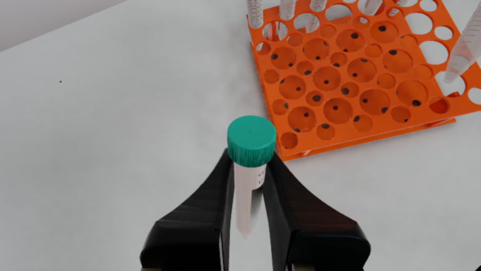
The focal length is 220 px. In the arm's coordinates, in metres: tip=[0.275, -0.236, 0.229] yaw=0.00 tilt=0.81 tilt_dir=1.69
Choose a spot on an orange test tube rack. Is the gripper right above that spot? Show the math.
Orange test tube rack: at (439, 111)
Going straight down, the gripper lands at: (258, 175)
Offset right in the image ≈ 0.194 m
Offset up in the image ≈ 0.064 m
Image right, in the arm's axes = (cos(yaw), sin(yaw)) = (cos(0.00), sin(0.00)) = (1.000, 0.000)
Image up, in the arm's axes = (-sin(yaw), cos(yaw)) = (0.000, 1.000)
Move = offset right × image right + offset up × image up = 0.194 × (1.000, 0.000) + 0.064 × (0.000, 1.000) = (0.194, 0.064) m
Goal = tip + move = (0.275, -0.236) + (0.194, 0.064) = (0.469, -0.172) m
Length of the move = √(0.194² + 0.064²) = 0.204 m
Lined up (within 0.02 m)? 0.204 ≥ 0.02, so no
